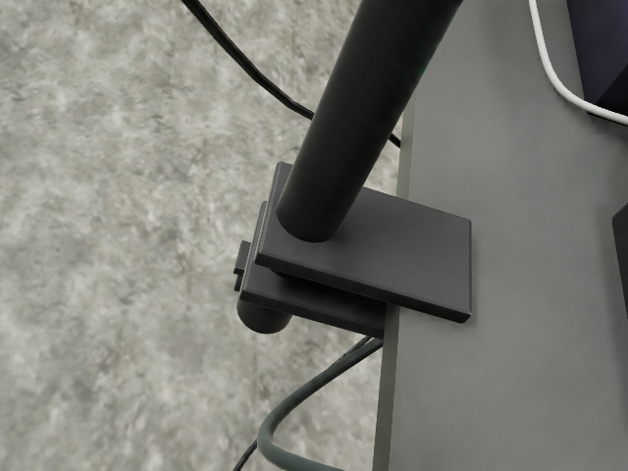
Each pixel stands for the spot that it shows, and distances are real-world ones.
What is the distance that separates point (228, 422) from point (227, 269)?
331 millimetres

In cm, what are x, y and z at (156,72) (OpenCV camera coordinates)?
(-38.4, -39.8, 182.3)

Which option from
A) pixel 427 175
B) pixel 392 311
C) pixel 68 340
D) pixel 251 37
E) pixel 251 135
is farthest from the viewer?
pixel 251 37

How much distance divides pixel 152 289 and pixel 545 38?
3.502ft

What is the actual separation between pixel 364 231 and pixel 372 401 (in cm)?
113.4

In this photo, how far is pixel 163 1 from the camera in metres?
1.99

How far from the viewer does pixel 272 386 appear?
140.1 centimetres

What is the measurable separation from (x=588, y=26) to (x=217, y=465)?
1.00m

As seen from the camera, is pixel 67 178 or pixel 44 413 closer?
pixel 44 413

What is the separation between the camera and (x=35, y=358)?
130.1 centimetres

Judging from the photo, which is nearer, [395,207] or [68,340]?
[395,207]

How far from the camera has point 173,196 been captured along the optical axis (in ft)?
5.26

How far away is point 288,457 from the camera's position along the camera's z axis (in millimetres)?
309

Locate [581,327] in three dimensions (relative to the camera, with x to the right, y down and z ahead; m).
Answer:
(0.135, 0.046, 0.377)

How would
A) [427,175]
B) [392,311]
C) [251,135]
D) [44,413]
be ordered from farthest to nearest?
[251,135] > [44,413] > [427,175] > [392,311]

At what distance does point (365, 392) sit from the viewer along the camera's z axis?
4.755 ft

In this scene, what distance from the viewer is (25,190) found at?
4.937 feet

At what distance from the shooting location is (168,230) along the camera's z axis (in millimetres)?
1548

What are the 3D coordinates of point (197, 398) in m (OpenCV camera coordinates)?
(-0.209, 0.293, 1.343)

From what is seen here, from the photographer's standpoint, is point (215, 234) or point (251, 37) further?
point (251, 37)

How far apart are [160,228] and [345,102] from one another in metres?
1.31

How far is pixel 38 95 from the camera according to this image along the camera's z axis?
166.8 centimetres

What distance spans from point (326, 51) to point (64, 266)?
99.6cm
